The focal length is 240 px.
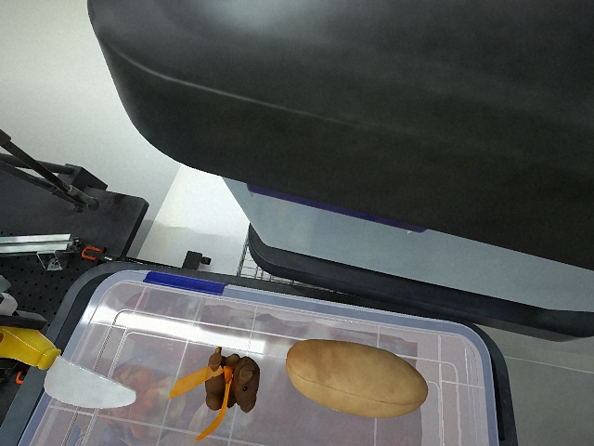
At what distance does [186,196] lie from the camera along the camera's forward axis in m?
1.47

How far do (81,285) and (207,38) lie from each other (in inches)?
17.02

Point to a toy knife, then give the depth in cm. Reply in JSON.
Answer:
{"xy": [82, 389], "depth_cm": 19.4}

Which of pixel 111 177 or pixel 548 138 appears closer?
pixel 548 138

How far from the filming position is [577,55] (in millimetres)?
107

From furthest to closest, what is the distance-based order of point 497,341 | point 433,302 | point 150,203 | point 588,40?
point 150,203
point 497,341
point 433,302
point 588,40

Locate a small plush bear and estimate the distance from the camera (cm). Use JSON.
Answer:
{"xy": [238, 373], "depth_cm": 24.5}

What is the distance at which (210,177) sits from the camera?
1.52 meters

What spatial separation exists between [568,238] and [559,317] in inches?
15.26

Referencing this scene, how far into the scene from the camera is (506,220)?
0.322ft

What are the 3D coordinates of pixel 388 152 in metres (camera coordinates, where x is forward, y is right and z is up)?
(0.085, 0.032, 0.025)

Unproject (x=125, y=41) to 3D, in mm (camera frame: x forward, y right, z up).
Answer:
(86, -61, 65)

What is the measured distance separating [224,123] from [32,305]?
77.7 cm

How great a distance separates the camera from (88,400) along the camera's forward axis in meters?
0.19

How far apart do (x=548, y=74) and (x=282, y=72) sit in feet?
0.36

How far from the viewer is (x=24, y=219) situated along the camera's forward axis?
638mm

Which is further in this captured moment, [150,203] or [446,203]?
[150,203]

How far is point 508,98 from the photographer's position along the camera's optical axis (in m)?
0.09

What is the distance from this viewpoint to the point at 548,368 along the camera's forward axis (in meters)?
0.88

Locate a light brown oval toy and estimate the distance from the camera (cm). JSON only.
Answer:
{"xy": [311, 373], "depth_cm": 22.5}
